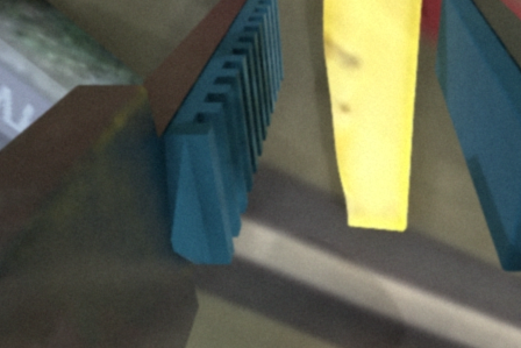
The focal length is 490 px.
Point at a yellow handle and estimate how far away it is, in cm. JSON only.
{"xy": [385, 18], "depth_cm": 9.1}
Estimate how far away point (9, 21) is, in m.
0.09
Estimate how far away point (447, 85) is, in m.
0.08
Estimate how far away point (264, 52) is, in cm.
7.1
